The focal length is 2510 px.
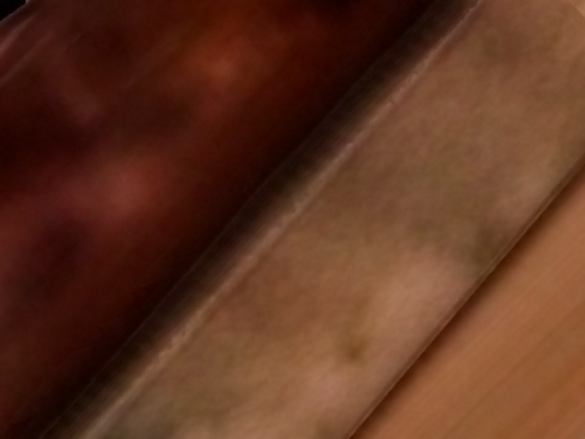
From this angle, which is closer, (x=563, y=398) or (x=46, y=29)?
(x=563, y=398)

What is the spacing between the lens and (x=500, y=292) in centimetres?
29.0

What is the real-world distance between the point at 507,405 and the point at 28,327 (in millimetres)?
57

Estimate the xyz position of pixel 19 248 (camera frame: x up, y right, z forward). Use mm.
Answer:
(-3, -31, 283)

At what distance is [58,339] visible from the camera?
0.285 metres

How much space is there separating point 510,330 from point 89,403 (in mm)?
51

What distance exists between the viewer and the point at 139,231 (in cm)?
28.8

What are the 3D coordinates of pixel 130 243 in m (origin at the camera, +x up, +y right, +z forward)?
(-0.003, -0.019, 0.287)

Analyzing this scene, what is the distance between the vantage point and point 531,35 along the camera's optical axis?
11.85 inches

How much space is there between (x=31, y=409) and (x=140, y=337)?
0.057 feet

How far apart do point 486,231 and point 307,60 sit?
29 mm

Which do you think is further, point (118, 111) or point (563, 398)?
point (118, 111)

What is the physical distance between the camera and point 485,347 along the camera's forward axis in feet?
0.919

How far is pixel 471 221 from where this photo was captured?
29.7 cm

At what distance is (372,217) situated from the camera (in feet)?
0.960

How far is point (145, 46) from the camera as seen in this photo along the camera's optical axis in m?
0.291

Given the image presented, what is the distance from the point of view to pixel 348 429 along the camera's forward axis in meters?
0.291

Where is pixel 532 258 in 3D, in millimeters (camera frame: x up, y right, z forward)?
(-5, 28, 291)

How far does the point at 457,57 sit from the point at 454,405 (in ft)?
0.152
